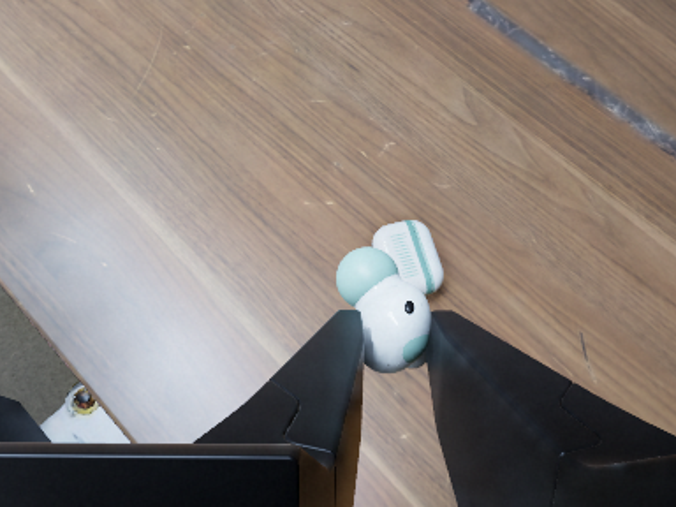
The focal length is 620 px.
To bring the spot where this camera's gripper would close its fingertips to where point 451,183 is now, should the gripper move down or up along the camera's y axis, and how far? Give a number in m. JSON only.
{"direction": "up", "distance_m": 0.072}

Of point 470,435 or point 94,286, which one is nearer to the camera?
point 470,435

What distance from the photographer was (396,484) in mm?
416

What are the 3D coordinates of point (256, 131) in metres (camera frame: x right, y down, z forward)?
(-0.068, -0.102, 0.515)

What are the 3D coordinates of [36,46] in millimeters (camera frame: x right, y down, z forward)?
(-263, -180, 537)

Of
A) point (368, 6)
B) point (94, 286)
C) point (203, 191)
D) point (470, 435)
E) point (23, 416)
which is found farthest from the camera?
point (23, 416)

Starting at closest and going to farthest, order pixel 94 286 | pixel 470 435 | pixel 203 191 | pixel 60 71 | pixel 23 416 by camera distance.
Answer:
pixel 470 435
pixel 94 286
pixel 203 191
pixel 60 71
pixel 23 416

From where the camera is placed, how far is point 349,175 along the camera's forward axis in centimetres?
50.3

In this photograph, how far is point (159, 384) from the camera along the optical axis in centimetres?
43.4

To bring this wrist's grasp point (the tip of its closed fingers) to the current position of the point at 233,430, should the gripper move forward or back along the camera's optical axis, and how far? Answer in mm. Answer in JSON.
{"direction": "back", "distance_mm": 49}

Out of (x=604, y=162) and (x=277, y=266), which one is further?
(x=604, y=162)

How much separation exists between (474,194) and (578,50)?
0.183 metres

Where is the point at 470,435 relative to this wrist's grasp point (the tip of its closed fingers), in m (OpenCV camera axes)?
(0.009, 0.010, -0.027)

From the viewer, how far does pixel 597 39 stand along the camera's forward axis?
565 mm

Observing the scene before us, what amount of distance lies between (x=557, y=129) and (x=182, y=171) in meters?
0.316

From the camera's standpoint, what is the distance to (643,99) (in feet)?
1.780

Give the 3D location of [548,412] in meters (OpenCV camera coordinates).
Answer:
(0.024, 0.018, 0.069)

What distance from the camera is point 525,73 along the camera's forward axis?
0.548m

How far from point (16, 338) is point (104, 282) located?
39.83 inches

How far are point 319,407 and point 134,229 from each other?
43.8cm

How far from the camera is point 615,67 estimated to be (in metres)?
0.554

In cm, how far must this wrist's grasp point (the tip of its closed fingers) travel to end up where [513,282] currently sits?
38.2

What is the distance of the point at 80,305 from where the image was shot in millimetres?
453

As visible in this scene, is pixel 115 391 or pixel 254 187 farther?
pixel 254 187

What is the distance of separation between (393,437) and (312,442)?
15.11 inches

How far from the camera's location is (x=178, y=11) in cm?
55.8

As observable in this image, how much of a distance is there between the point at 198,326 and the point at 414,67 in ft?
0.956
